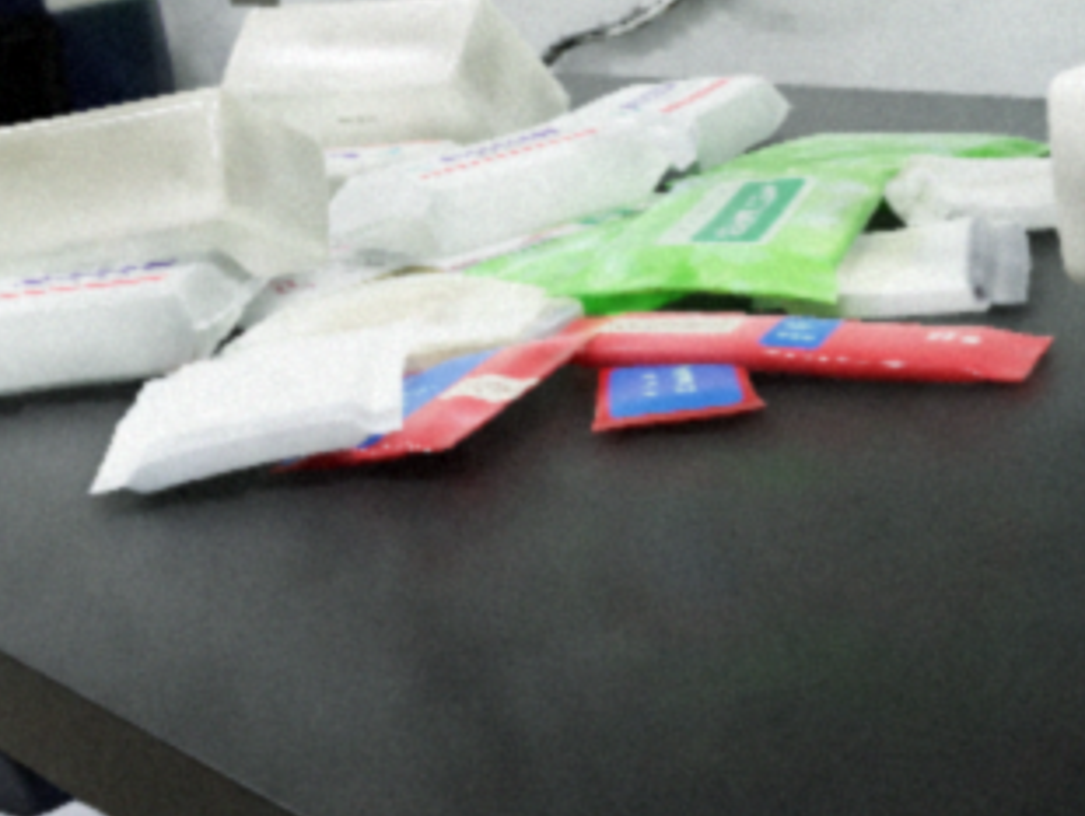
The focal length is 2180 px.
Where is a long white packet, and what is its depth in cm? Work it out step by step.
Location: (201, 432)
Endpoints: (112, 441), (402, 376)
Size in pixels = sqrt((402 - 112)**2 + (441 - 376)**2) = 297 px
Physical size ~ 8.8 cm
Depth = focal length * physical size / size in pixels = 2180 * 8.8 / 297 = 64.6 cm
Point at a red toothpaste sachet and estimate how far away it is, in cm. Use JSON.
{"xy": [799, 348], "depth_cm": 62.7}
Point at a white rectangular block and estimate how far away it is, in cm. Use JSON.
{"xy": [110, 169], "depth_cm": 74.7}
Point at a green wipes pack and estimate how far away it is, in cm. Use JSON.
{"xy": [778, 236], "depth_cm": 70.3}
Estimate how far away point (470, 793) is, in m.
0.40
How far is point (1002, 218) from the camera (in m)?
0.75
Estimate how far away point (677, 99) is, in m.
0.95
